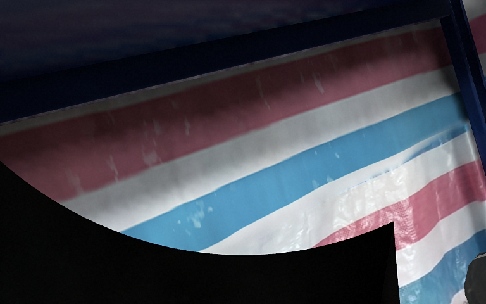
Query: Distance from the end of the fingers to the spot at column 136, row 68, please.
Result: Approximately 44.8 centimeters.
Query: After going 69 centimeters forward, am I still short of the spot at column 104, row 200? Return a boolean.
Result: False
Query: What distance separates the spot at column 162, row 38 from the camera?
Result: Approximately 48.7 centimeters.
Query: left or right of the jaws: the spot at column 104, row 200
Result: Left.
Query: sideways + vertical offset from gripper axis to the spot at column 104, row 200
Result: 16.8 centimeters left, 19.4 centimeters down.
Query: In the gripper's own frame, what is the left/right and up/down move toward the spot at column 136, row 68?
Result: 13.5 centimeters left, 6.1 centimeters down.
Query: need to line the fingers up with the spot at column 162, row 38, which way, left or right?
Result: Left.
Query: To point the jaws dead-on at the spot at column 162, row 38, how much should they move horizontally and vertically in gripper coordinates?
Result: 9.9 centimeters left, 2.4 centimeters down.
